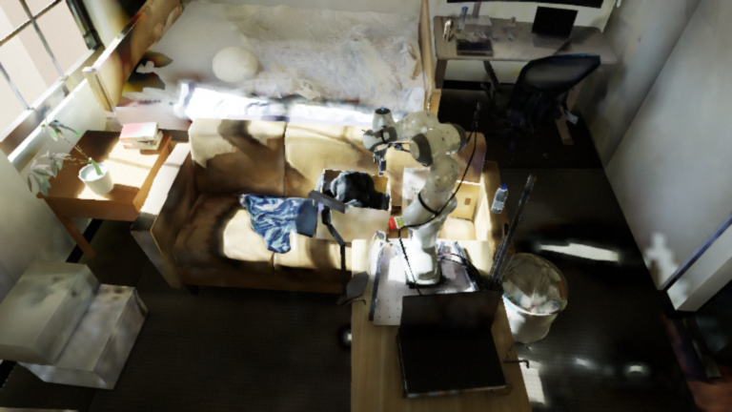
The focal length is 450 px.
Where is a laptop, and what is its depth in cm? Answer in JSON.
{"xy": [467, 361], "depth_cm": 168.6}
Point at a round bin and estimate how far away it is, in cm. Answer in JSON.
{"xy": [526, 321], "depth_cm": 247.6}
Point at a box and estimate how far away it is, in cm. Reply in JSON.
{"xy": [120, 314], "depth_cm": 244.1}
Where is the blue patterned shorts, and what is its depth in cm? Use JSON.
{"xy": [275, 225], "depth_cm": 260.4}
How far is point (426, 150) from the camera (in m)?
1.568
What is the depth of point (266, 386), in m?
2.451
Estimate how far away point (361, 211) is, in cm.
237.7
